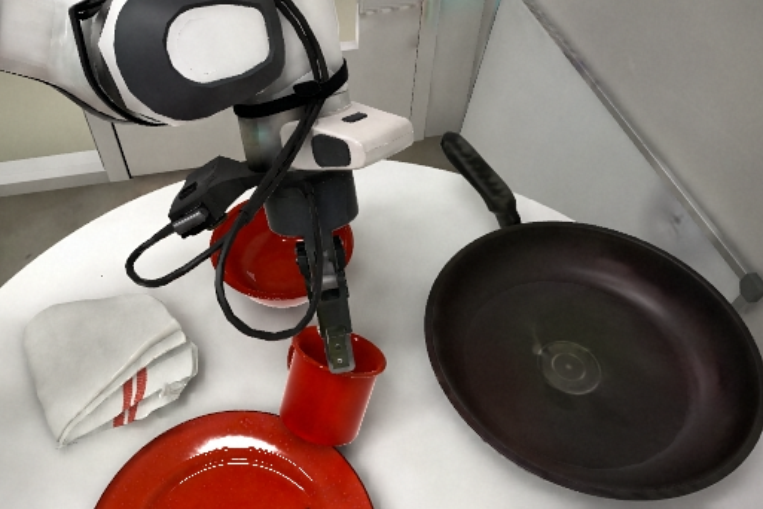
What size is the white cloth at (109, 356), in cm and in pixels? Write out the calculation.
Real size: about 16.4 cm
Opposite edges: (34, 384), (181, 331)
Size in pixels = sqrt((181 - 34)^2 + (384 - 331)^2) = 156 px
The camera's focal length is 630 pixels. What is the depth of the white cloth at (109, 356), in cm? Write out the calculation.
Distance = focal length * real size / size in pixels = 630 * 16.4 / 156 = 66.2 cm
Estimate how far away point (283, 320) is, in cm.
72.8
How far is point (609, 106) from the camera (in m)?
1.194
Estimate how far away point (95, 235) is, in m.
0.832
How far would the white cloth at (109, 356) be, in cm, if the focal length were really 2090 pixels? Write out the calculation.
Distance = focal length * real size / size in pixels = 2090 * 16.4 / 156 = 219.7 cm
